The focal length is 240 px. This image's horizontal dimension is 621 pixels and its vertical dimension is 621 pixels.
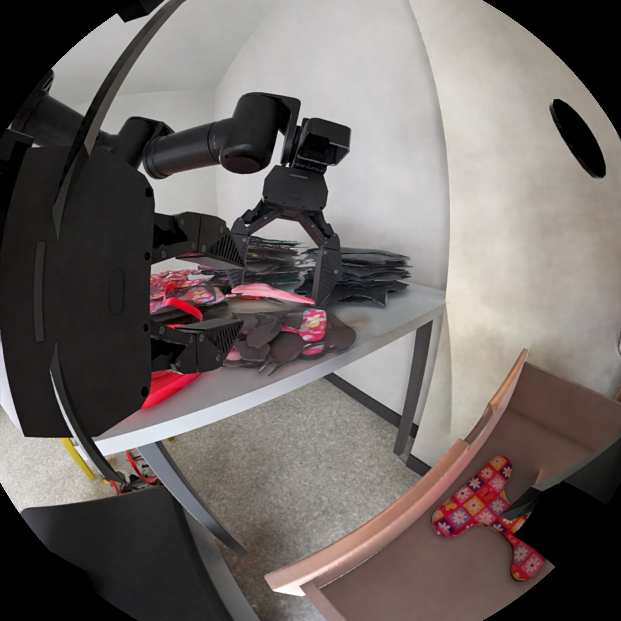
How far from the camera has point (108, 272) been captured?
0.052 meters

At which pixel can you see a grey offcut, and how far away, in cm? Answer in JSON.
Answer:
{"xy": [259, 333], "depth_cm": 41.9}

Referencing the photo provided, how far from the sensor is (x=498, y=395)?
249 millimetres

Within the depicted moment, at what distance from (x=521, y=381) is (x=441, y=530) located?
0.323 m

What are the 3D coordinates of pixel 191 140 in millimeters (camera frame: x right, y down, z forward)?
(-177, -254, 274)

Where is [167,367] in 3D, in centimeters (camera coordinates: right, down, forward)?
(-7.2, 2.8, 10.6)

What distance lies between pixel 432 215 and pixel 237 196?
1.693m

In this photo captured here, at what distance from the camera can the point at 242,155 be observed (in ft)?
0.904

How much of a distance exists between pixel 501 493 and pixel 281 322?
485 millimetres

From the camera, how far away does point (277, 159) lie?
1226mm

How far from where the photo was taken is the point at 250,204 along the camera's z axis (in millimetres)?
1660

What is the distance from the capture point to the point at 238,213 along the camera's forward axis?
74.90 inches

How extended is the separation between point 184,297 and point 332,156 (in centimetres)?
52.4

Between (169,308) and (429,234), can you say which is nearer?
(169,308)

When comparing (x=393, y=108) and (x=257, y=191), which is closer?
(x=393, y=108)

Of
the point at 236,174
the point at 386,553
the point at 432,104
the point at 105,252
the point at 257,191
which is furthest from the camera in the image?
the point at 236,174

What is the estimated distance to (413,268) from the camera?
0.745m

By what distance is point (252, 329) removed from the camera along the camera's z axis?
44.9 centimetres
